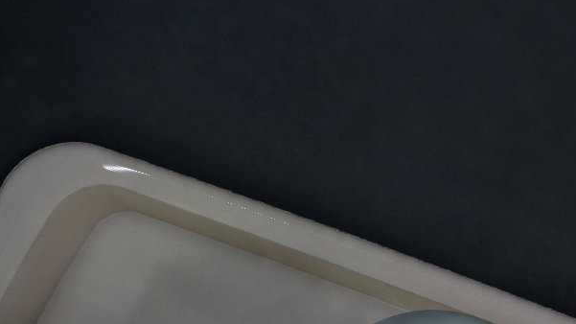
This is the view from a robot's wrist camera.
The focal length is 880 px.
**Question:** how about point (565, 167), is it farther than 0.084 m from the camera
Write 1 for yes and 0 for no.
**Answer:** 1

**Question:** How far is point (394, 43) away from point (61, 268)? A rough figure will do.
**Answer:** 0.09 m

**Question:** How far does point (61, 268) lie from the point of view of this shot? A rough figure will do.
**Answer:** 0.21 m

